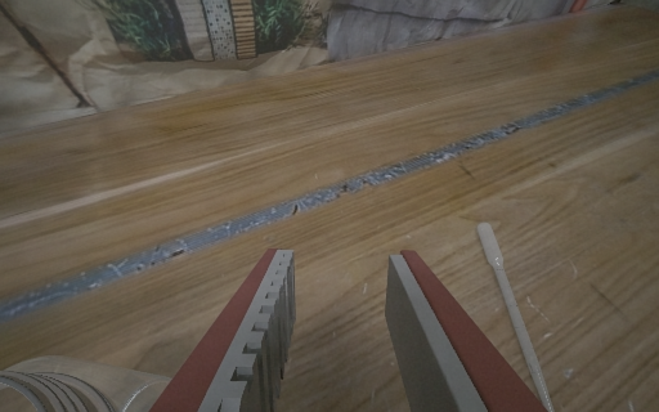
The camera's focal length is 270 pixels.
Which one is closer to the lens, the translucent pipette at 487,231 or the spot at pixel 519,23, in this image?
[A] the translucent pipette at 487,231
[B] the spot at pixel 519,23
[A]
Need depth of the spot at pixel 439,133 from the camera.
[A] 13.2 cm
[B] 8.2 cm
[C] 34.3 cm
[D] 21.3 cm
[C]
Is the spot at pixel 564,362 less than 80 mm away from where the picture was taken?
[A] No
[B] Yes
[A]
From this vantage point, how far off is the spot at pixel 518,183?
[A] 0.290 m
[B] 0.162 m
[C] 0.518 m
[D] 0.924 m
[A]
